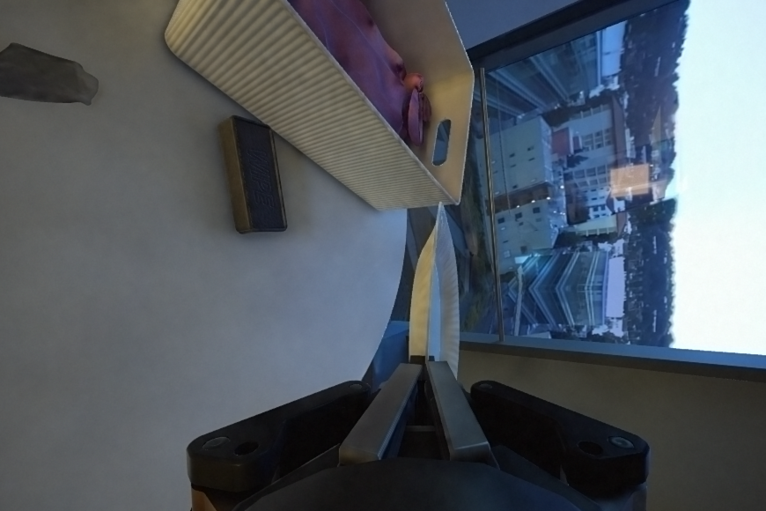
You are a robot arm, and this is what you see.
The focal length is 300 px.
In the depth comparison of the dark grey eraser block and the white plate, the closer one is the white plate.
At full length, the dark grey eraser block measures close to 12.9 cm.
